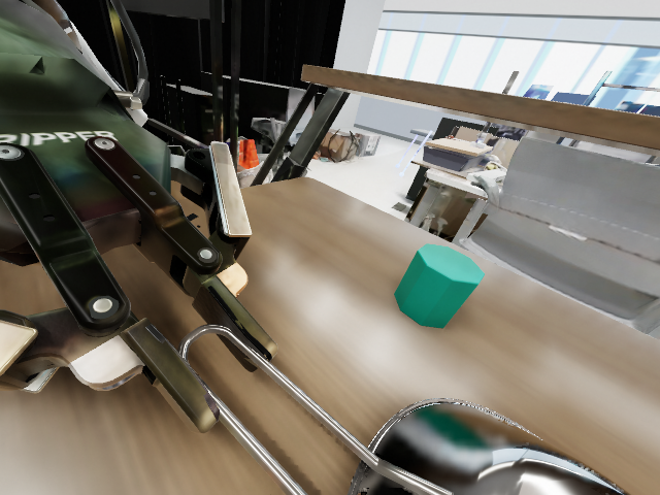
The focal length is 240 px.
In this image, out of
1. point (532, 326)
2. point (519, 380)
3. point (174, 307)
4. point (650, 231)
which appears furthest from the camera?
point (650, 231)

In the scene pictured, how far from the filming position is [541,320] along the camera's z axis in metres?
0.197

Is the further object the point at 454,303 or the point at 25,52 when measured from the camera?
the point at 454,303

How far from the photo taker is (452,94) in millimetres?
185

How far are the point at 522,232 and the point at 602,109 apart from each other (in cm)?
73.7

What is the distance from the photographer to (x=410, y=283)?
6.21 inches

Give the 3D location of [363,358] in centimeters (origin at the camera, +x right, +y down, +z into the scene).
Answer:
(1.6, 6.0, 13.0)

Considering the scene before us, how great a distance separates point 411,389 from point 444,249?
0.089m

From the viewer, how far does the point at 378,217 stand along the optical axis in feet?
0.948

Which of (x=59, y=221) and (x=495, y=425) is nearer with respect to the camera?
(x=59, y=221)

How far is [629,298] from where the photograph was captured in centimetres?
67.9

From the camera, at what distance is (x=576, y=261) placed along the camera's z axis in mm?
702

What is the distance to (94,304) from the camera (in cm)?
5.7

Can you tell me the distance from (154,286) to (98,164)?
0.080 m

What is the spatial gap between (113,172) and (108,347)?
0.060 m

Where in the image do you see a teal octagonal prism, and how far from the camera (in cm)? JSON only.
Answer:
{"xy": [422, 291], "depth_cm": 15.1}

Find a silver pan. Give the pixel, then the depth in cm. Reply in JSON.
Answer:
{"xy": [428, 449], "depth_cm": 7.7}

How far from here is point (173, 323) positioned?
116 mm

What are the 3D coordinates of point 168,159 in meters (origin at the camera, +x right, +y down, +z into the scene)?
(-0.079, -0.043, 0.105)
